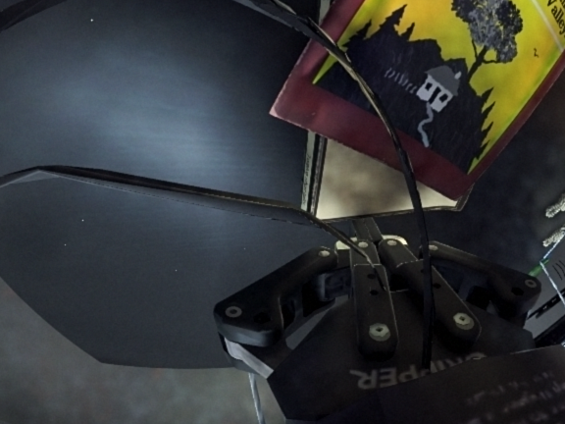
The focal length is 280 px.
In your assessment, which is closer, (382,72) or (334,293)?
(382,72)

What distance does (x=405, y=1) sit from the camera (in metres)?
0.059

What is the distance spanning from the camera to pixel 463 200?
0.151 m

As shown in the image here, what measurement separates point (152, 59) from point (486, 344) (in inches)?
5.82

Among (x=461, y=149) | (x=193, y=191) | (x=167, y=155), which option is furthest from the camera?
(x=167, y=155)

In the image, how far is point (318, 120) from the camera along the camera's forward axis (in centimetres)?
8.9

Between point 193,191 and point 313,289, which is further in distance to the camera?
point 313,289

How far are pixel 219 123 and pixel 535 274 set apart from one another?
1.038m

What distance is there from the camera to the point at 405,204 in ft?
0.490

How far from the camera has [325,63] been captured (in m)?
0.075

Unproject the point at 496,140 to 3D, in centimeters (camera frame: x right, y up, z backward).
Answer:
(9.5, 3.0, -9.5)

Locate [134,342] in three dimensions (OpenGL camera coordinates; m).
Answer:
(-0.184, -0.162, -0.289)

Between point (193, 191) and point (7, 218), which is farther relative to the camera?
point (7, 218)

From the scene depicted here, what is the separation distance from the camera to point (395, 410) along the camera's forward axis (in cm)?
3.3

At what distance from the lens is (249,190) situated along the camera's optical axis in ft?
0.472

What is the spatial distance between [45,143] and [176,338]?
0.256m

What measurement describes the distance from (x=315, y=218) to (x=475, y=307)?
0.067m

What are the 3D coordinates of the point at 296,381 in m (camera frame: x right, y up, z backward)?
(0.003, -0.043, -0.061)

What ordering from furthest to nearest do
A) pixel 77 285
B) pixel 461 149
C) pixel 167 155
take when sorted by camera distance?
pixel 77 285 > pixel 167 155 > pixel 461 149

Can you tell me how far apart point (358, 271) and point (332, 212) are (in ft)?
0.176

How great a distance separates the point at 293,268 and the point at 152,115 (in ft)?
0.282

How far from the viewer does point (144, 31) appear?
0.079 metres

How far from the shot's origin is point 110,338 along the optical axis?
0.907 ft
